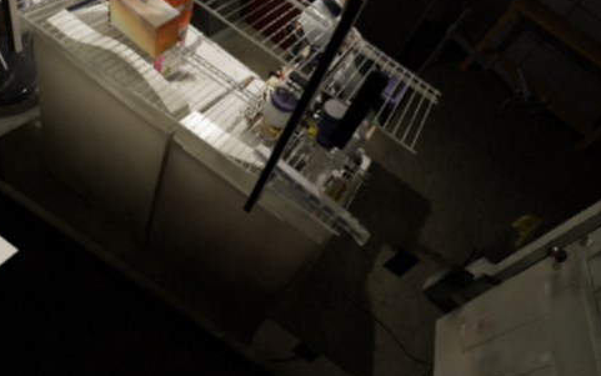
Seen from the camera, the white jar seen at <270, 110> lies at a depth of one hundred thirty-four centimetres.
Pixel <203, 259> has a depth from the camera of two hundred four centimetres.
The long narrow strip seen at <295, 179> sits one hundred twenty-three centimetres from the camera.
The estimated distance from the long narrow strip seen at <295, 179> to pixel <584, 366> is one hundred twenty-five centimetres.
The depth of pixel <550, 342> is one hundred sixty-seven centimetres.
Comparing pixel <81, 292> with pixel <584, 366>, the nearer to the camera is pixel <584, 366>.
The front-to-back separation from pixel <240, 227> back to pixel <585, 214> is fifty-three centimetres.
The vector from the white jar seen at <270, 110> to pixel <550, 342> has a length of one hundred forty-three centimetres.
